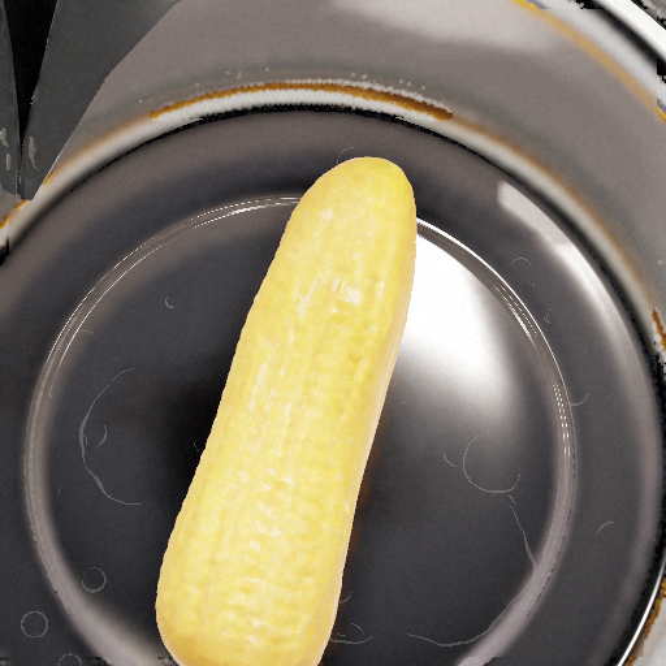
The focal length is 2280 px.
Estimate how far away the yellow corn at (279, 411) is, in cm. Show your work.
Real size ~ 3.6 cm
Endpoints: (221, 397), (374, 434)
Apparent size = sqrt((374 - 221)**2 + (434 - 397)**2) = 157 px
Depth = focal length * real size / apparent size = 2280 * 3.6 / 157 = 52.3 cm
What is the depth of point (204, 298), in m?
0.56
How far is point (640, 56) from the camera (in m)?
0.49
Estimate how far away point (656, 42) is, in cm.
49.3
